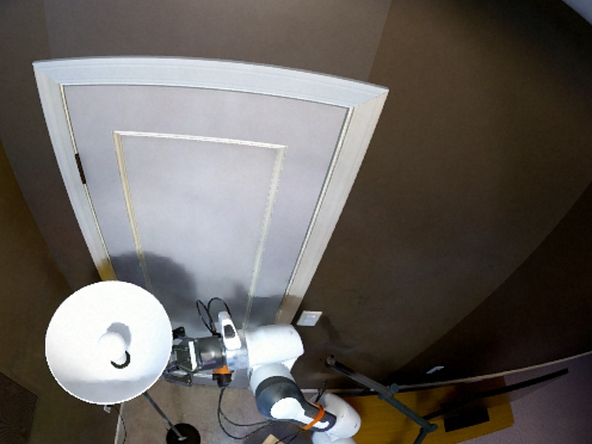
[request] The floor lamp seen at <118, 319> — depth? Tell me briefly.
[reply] It's roughly 61cm from the lens.
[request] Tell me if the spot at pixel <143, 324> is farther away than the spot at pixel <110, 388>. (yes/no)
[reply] Yes
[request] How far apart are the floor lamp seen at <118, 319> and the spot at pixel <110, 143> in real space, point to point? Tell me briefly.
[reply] Roughly 39cm.
